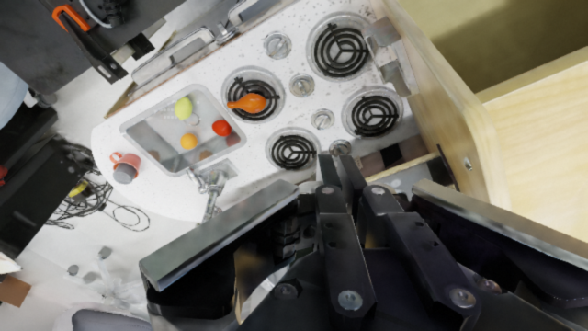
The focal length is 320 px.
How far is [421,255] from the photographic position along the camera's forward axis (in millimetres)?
83

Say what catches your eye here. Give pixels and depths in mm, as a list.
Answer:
- yellow-green lemon (184, 109): 741 mm
- grey cylinder (125, 176): 746 mm
- orange toy food (259, 103): 641 mm
- stove knob (279, 46): 588 mm

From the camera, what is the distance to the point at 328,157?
157 mm

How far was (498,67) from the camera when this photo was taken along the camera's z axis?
44.3cm

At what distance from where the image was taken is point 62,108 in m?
1.355

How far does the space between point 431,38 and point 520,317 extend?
0.417 m

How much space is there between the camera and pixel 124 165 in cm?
75.3

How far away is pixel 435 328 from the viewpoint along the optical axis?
71 millimetres

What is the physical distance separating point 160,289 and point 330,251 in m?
0.043

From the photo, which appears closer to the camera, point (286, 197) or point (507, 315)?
point (507, 315)

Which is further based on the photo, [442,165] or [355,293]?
[442,165]

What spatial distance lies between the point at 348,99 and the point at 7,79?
807 mm

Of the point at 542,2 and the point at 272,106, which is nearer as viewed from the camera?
the point at 542,2

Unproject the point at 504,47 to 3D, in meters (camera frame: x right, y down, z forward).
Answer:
(0.278, -0.156, 0.424)

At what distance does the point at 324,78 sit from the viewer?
2.099ft

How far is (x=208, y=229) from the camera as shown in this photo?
9.3 cm

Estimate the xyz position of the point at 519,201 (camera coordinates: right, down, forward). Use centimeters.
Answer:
(17.1, 2.7, 24.3)
